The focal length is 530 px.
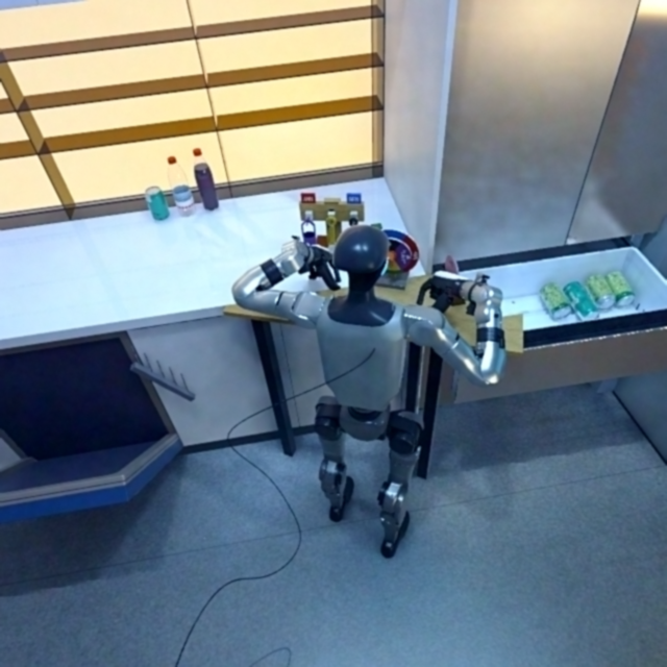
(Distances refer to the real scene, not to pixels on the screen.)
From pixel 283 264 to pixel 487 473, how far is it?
1.302m

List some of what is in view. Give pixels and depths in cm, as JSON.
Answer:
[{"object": "green drink can", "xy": [548, 294], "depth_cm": 184.0}, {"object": "water bottle", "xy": [179, 194], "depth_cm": 190.7}, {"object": "work table", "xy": [273, 386], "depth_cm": 188.1}]

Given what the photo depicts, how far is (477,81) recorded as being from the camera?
52.95 inches

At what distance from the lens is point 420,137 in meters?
1.504

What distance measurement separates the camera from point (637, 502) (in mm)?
2010

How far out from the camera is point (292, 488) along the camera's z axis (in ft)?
7.009

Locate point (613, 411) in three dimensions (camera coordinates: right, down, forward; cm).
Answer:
(120.5, 33.4, 229.2)

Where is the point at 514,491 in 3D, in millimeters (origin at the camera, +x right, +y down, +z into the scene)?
(704, 614, 2071)

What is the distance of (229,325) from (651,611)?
1.679 meters

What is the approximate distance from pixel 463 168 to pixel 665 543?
1520mm

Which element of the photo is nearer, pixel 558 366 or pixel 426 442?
pixel 558 366

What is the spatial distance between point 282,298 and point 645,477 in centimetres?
168.4

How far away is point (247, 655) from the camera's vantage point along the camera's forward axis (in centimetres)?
174.2

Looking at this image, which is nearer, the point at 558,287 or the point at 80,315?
the point at 80,315

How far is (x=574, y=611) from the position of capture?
5.812 ft

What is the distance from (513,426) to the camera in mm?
2269

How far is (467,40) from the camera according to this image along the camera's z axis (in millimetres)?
1270

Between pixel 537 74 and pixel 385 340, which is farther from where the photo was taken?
pixel 537 74
